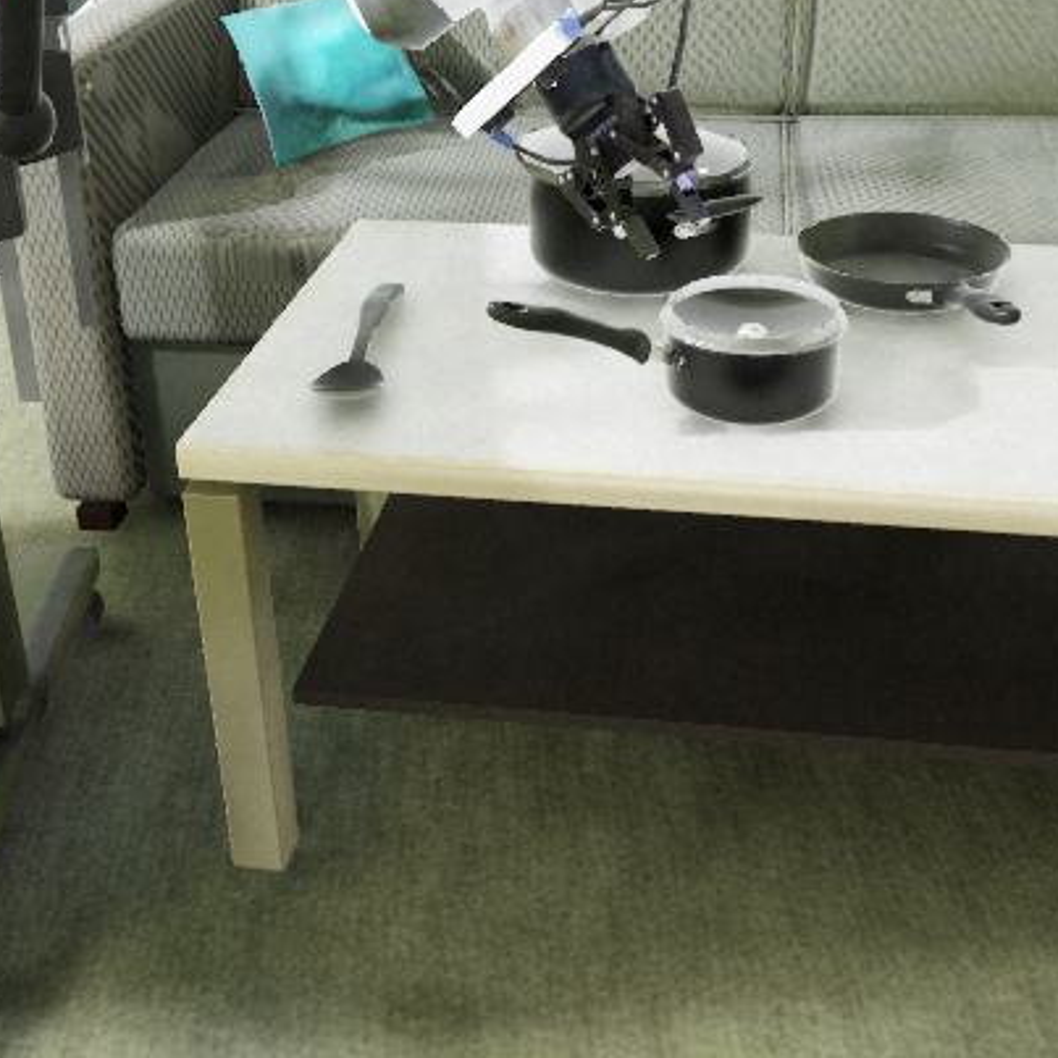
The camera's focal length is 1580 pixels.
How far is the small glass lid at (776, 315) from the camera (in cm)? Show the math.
True span: about 15.1 cm
Opposite edges: (658, 315), (845, 315)
Apparent span = 845 - 658 = 187 px
Distance from the camera = focal length * true span / apparent span = 1580 * 15.1 / 187 = 127.6 cm
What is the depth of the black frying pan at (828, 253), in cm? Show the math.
True span: about 20.3 cm
Opposite edges: (798, 250), (1002, 273)
Apparent span = sqrt((1002 - 798)^2 + (273 - 250)^2) = 205 px
Distance from the camera = focal length * true span / apparent span = 1580 * 20.3 / 205 = 156.5 cm
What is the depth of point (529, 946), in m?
1.386
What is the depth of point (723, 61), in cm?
223.0
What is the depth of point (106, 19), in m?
1.987
